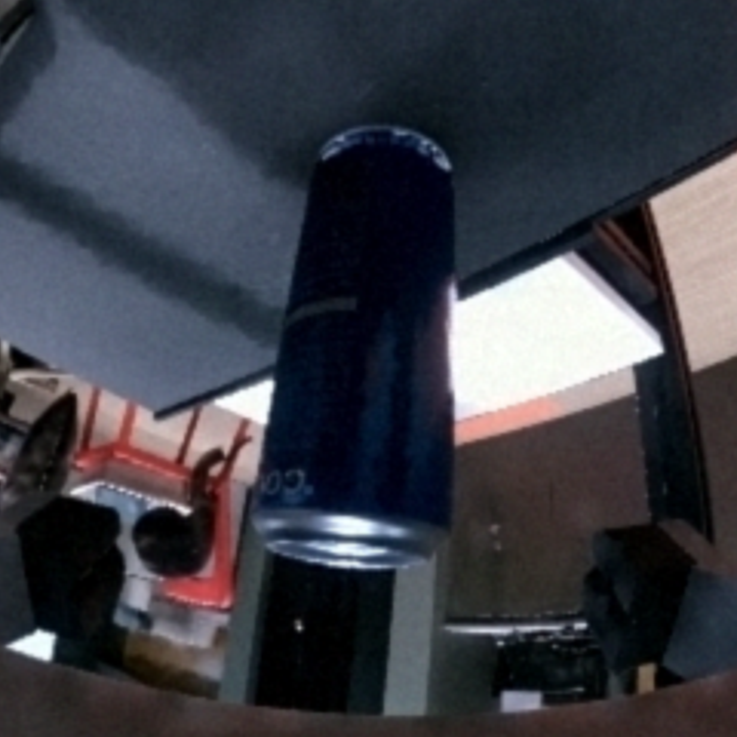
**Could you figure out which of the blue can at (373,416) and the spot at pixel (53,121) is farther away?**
Ranking the blue can at (373,416) and the spot at pixel (53,121) by depth, the farther comes out as the spot at pixel (53,121).

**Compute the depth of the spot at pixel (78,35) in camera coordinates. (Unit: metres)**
The spot at pixel (78,35) has a depth from the camera of 0.16m.

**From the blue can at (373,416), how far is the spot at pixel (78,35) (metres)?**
The straight-line distance between the blue can at (373,416) and the spot at pixel (78,35) is 0.15m.

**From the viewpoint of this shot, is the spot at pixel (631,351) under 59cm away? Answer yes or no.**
Yes

